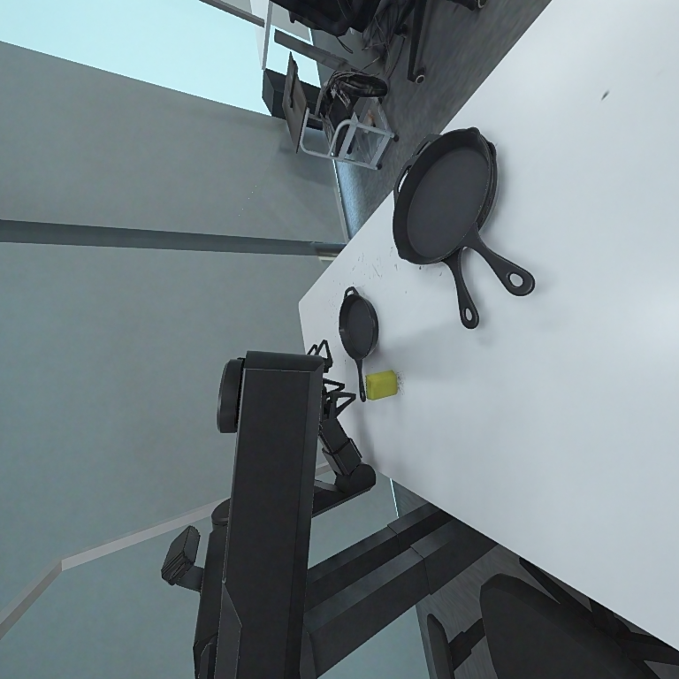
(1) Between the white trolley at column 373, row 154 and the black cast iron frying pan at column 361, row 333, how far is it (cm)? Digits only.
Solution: 173.5
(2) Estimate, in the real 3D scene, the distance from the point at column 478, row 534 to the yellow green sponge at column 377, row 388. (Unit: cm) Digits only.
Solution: 43.4
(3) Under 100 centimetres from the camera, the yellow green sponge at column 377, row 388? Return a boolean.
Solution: true
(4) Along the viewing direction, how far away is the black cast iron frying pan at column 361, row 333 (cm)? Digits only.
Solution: 82.4
